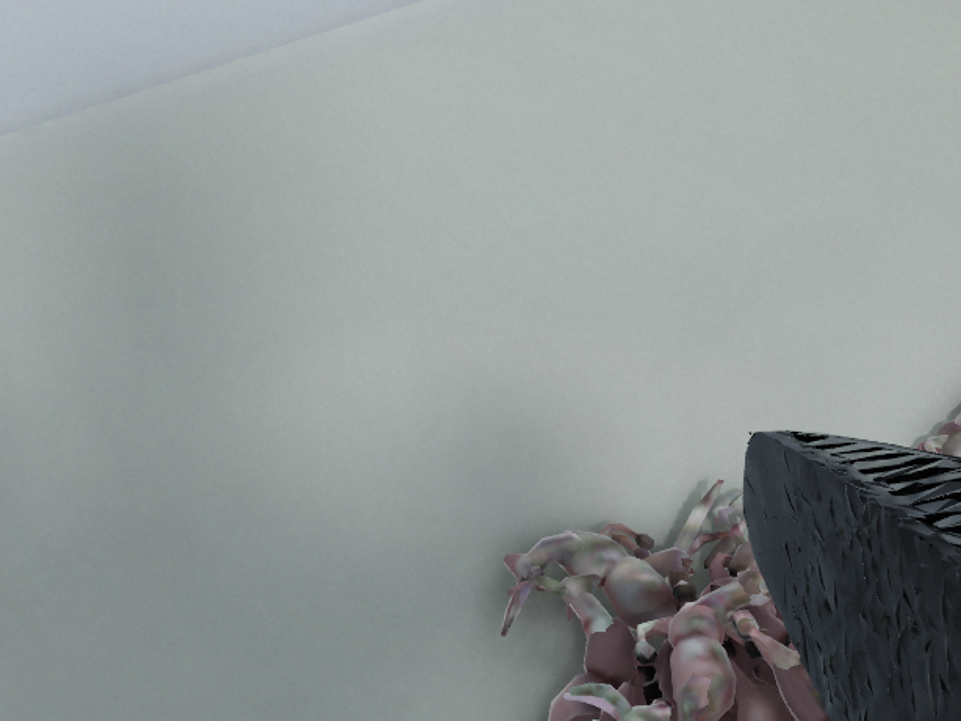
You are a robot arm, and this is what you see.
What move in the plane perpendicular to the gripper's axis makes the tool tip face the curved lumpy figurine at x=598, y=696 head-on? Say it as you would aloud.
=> Six centimetres to the right and eleven centimetres down.
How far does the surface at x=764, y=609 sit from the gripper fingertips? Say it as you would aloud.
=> Twenty-three centimetres.
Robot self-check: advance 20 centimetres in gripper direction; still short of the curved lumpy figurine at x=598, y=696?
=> No.
